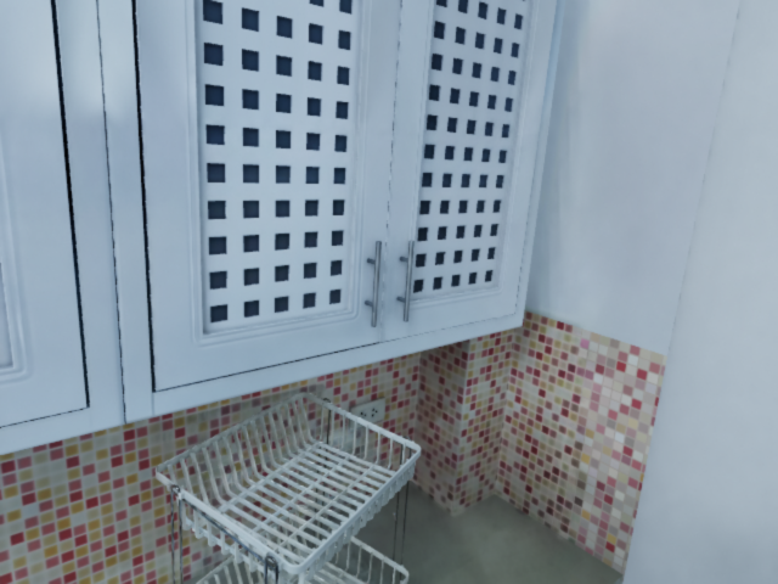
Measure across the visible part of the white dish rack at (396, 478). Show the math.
Real size ≈ 43.1 cm
Opposite edges: (166, 487), (408, 487)
Apparent size = 408 - 166 = 242 px
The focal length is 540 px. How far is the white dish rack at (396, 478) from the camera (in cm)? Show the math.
Distance = focal length × real size / apparent size = 540 × 43.1 / 242 = 96.2 cm
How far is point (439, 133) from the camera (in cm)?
97.7
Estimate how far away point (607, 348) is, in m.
1.278
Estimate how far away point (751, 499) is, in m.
1.085
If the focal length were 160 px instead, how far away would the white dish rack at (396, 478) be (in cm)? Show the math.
Distance = focal length × real size / apparent size = 160 × 43.1 / 242 = 28.5 cm
